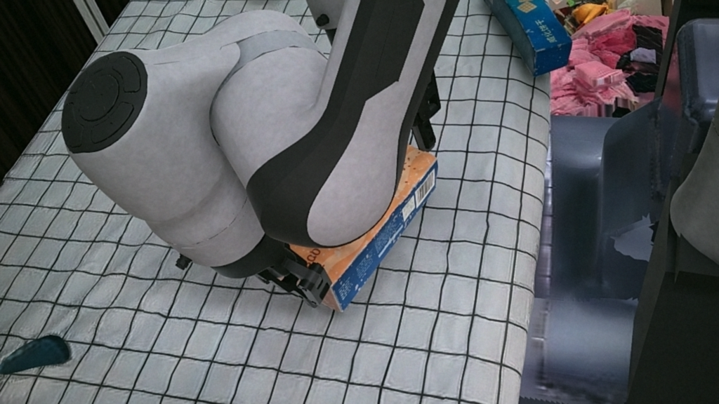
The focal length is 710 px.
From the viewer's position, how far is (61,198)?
0.98 meters

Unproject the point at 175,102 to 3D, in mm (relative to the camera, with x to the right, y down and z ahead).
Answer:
(-114, -62, 440)

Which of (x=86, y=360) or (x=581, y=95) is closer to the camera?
(x=86, y=360)

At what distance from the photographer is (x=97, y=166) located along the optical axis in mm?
434

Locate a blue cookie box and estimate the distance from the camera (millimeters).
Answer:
(532, 26), 984 millimeters

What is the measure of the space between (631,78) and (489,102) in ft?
2.26

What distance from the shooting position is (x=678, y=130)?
914 mm

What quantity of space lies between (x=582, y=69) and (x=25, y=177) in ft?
3.63

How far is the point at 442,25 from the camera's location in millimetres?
391

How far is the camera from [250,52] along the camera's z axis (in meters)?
0.46

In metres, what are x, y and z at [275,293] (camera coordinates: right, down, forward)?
(-0.097, 0.106, 0.823)

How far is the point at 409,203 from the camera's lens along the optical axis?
2.527 feet

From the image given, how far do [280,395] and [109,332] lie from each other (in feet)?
0.75

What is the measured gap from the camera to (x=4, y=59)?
52.97 inches

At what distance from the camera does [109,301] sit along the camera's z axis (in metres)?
0.85

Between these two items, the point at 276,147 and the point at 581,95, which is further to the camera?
the point at 581,95

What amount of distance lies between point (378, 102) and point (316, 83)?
0.06m

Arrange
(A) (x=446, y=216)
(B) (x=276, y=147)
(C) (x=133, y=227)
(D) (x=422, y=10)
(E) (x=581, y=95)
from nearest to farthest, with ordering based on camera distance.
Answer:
(D) (x=422, y=10) → (B) (x=276, y=147) → (A) (x=446, y=216) → (C) (x=133, y=227) → (E) (x=581, y=95)
